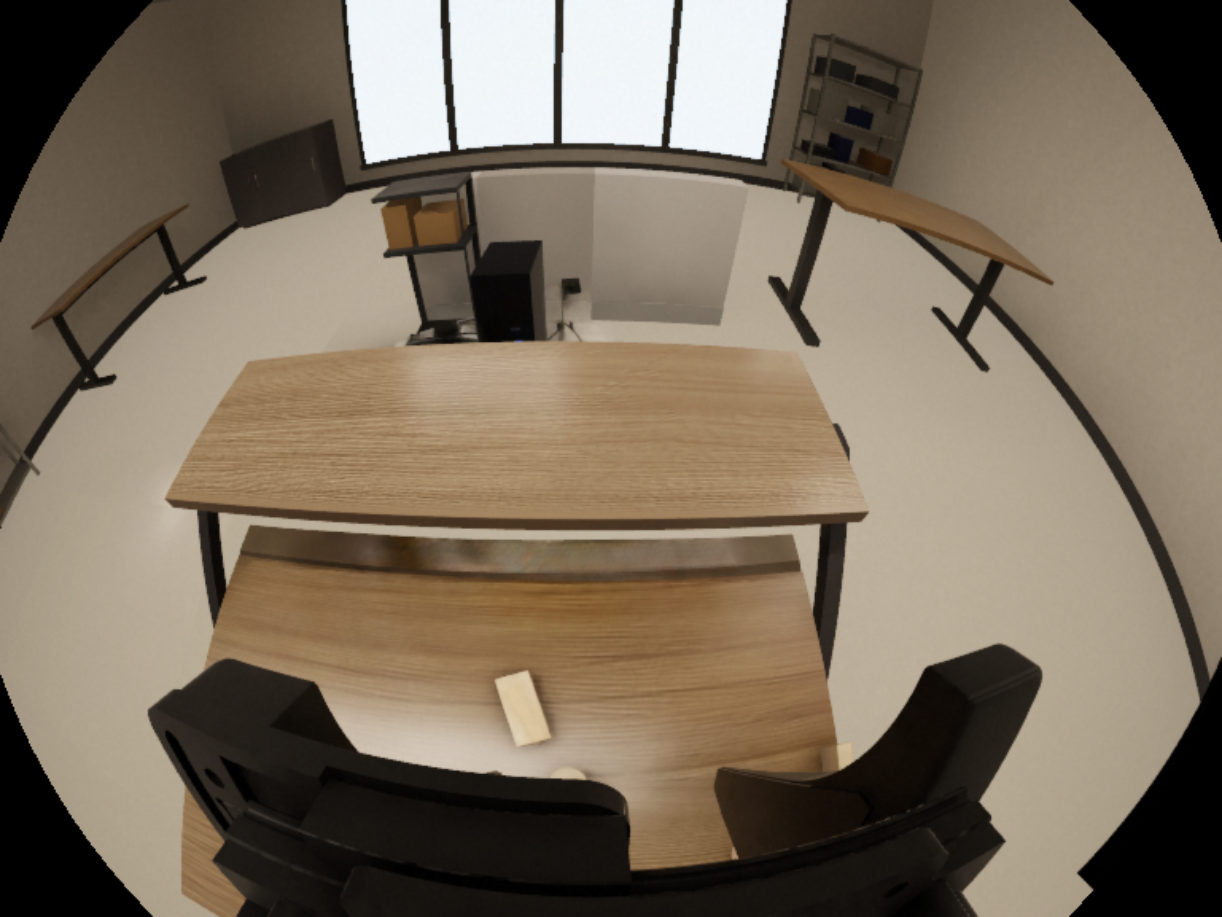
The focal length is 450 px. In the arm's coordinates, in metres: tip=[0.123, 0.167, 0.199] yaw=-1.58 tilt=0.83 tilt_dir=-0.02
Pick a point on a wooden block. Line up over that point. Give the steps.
Wooden block: at (517, 701)
Where the gripper would land: (598, 774)
Gap right in the picture: about -0.065 m
Gap up in the picture: about 0.060 m
Picture right, in the arm's axes = (cos(yaw), sin(yaw)) = (cos(-1.58), sin(-1.58)) = (-0.009, -1.000)
Picture up, in the arm's axes = (-sin(yaw), cos(yaw)) = (1.000, -0.009)
Move = gap right * picture right + gap up * picture up = -0.065 * (-0.009, -1.000) + 0.060 * (1.000, -0.009) = (0.061, 0.064) m
Goal = tip + move = (0.123, 0.167) + (0.061, 0.064) = (0.184, 0.231) m
Distance to move = sqrt(0.061^2 + 0.064^2) = 0.088 m
Already lined up (within 0.02 m)? 0.088 >= 0.02, so no
